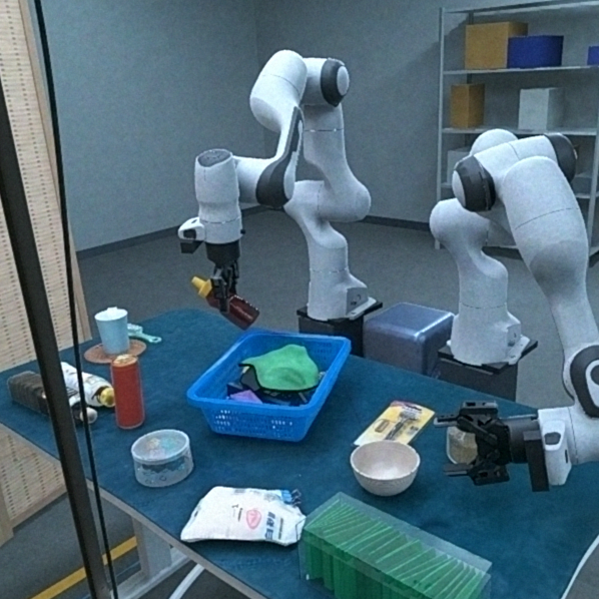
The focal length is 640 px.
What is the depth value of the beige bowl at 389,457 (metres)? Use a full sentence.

Relative to the camera, the beige bowl at 389,457 sits at a depth of 1.14 m.

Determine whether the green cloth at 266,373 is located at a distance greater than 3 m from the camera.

No

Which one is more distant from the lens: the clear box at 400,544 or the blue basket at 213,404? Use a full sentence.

Of the two, the clear box at 400,544 and the blue basket at 213,404, the farther is the blue basket.

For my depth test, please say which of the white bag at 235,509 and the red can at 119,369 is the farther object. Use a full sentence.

Of the pair the white bag at 235,509 and the red can at 119,369, the one farther out is the red can.

